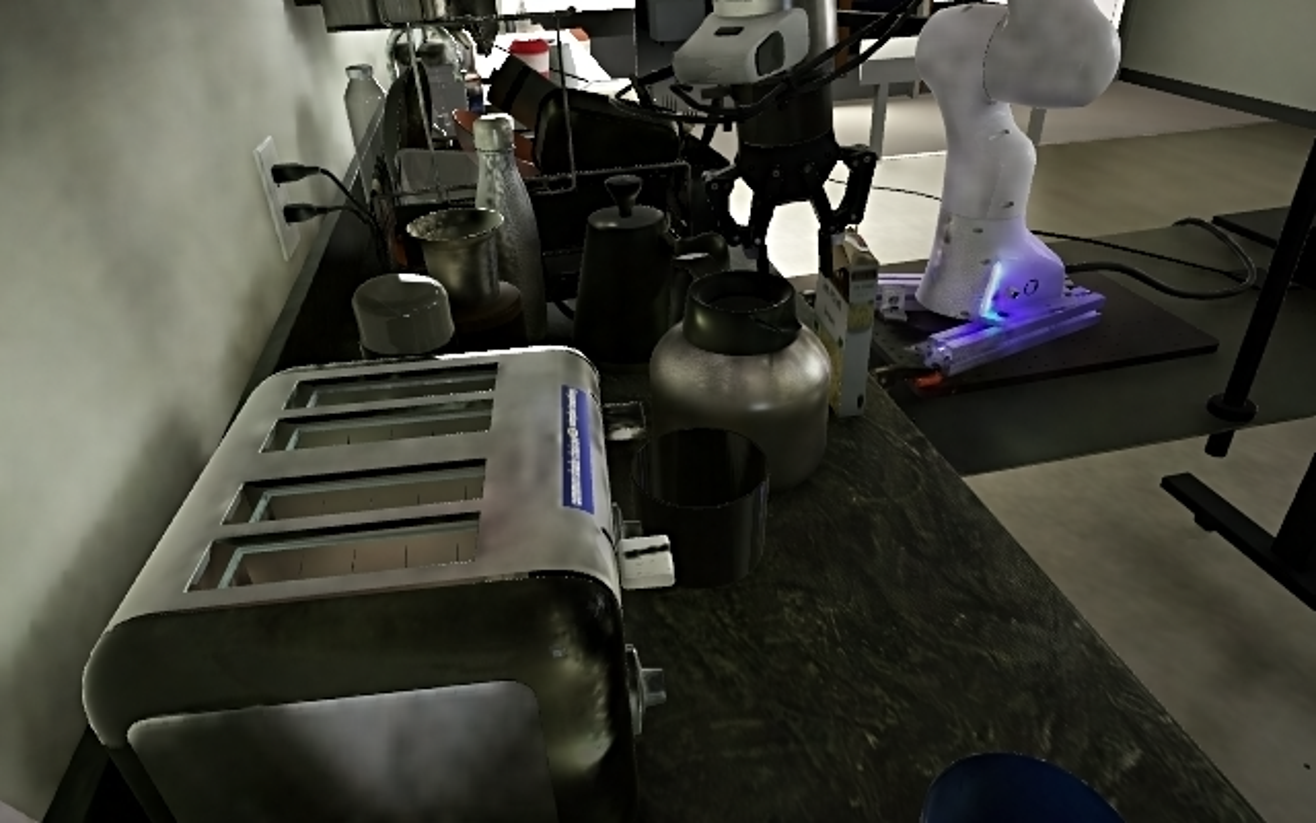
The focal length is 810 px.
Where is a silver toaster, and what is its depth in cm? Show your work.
Pixel: (449, 568)
Endpoints: (131, 584), (672, 584)
Span in the image = 672 - 131 = 541 px
True span ≈ 25.9 cm
Depth = focal length · true span / span in the image = 810 · 25.9 / 541 = 38.8 cm
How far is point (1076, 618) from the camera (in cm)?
58.4
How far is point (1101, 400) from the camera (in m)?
1.047
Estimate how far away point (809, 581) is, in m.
0.626
